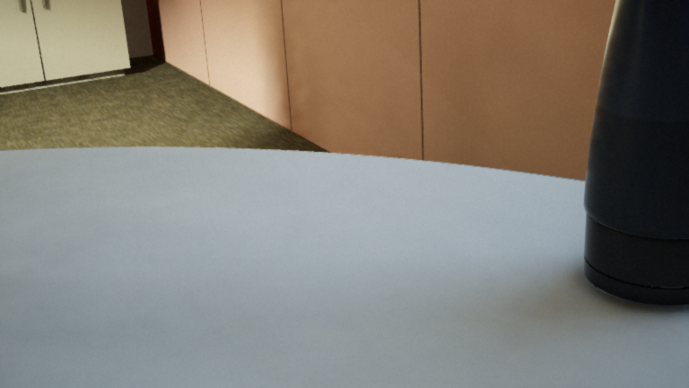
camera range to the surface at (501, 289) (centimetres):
37
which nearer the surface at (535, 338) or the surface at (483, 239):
surface at (535, 338)
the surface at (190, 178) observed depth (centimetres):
53
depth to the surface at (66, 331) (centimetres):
36
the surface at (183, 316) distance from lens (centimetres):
37
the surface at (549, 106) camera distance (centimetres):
184
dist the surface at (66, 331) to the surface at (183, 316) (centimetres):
5
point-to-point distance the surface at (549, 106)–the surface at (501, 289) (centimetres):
153
